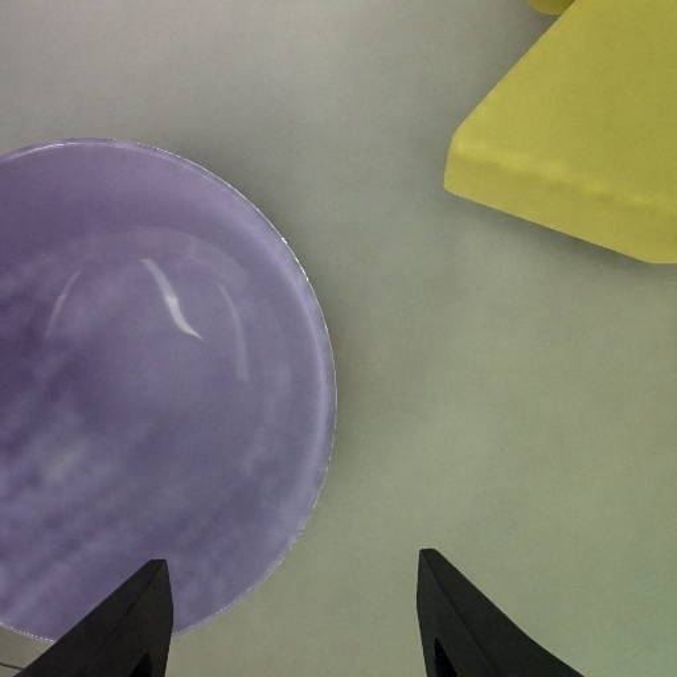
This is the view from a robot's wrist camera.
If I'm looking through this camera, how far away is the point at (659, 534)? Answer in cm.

18.6 cm

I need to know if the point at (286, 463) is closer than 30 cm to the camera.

yes

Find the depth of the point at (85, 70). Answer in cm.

20.6 cm

